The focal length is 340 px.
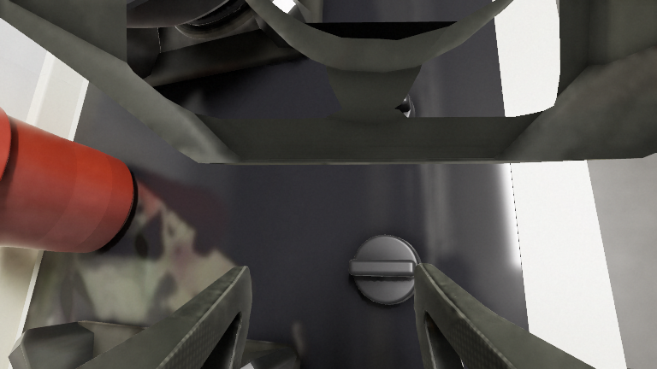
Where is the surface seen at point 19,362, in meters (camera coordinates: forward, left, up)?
(0.249, 0.228, -0.132)

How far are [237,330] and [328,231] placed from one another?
15.8cm

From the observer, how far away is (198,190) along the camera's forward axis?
0.307 metres

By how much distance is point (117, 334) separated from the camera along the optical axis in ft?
0.918

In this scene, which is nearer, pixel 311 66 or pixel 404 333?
pixel 404 333

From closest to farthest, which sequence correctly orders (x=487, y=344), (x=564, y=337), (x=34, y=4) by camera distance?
(x=34, y=4), (x=487, y=344), (x=564, y=337)

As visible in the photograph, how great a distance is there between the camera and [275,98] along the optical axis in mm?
306

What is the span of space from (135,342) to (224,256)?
22.2cm

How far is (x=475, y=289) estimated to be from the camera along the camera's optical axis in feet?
0.691

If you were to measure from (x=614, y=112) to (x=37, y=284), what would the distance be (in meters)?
0.466

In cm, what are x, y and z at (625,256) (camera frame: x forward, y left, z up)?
(83.1, -73.4, -17.8)

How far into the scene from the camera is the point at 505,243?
21.2cm

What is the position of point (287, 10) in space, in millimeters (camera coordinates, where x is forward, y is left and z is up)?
(261, 32, 135)

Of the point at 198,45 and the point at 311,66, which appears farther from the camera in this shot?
the point at 198,45

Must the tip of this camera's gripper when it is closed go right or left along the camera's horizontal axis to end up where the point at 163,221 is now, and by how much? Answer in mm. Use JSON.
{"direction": "left", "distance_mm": 153}

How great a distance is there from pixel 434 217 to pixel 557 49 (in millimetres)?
149

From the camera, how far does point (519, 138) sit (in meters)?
0.024

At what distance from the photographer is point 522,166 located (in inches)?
8.90

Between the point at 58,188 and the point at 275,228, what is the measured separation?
6.63 inches

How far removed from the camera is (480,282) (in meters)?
0.211

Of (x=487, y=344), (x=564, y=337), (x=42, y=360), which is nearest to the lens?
(x=487, y=344)

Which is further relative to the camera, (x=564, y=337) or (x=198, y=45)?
(x=198, y=45)

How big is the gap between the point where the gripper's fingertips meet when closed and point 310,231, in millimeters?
148

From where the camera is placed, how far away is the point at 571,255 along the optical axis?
20.3cm

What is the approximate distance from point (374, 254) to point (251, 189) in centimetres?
12.3

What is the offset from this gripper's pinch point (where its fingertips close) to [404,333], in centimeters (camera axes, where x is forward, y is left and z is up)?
(10.5, -4.8, -6.5)

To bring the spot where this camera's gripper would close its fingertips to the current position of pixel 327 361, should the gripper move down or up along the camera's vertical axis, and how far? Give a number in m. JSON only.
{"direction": "down", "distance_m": 0.089}
